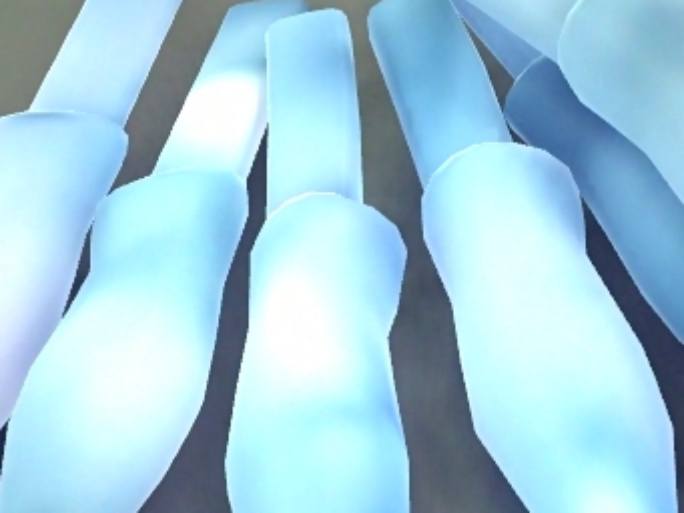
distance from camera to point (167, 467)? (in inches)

Approx. 33.9 inches.

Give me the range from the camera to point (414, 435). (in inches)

Approx. 34.4 inches.

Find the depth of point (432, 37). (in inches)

Approx. 36.8 inches.

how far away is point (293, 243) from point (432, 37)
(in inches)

Approx. 3.2 inches.

